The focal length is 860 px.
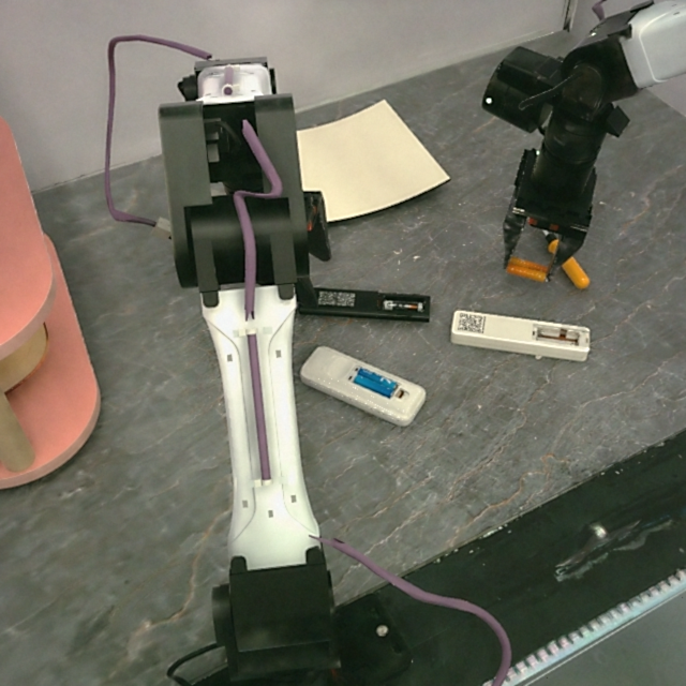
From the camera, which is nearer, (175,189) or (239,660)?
(175,189)

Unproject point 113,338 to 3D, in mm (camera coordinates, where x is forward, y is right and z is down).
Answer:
(972, -261, -5)

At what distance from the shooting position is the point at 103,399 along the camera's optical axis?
0.91 meters

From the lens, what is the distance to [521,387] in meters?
0.92

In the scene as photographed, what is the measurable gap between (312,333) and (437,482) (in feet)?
0.77

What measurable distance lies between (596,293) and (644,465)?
0.24 m

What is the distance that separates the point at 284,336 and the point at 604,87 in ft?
1.28

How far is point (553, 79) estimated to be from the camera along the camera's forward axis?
0.81 m

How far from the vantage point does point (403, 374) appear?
0.93 metres

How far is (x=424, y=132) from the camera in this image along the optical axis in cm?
122.6

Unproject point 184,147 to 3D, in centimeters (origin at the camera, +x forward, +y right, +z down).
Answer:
(56.8, -10.5, -13.0)

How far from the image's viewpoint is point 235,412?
0.59 m

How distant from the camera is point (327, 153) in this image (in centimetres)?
117.9

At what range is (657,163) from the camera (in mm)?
1173

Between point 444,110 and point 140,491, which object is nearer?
point 140,491

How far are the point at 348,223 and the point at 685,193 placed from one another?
44.8 cm
